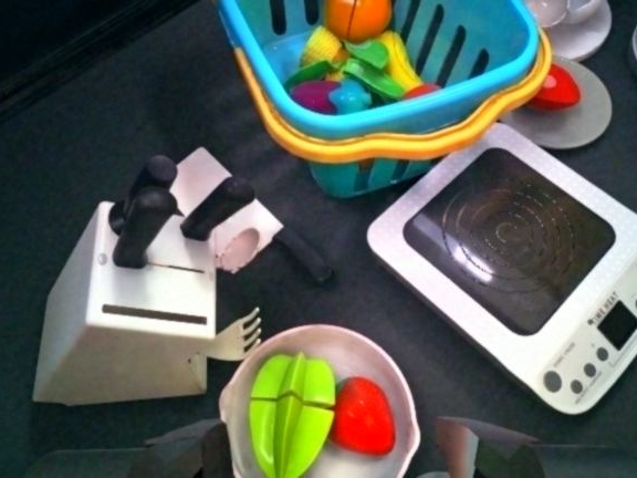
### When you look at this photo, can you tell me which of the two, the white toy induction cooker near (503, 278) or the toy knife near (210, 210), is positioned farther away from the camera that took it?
The white toy induction cooker.

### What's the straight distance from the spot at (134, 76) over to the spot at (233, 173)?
About 142 mm.

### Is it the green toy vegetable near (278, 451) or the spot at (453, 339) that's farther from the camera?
The spot at (453, 339).

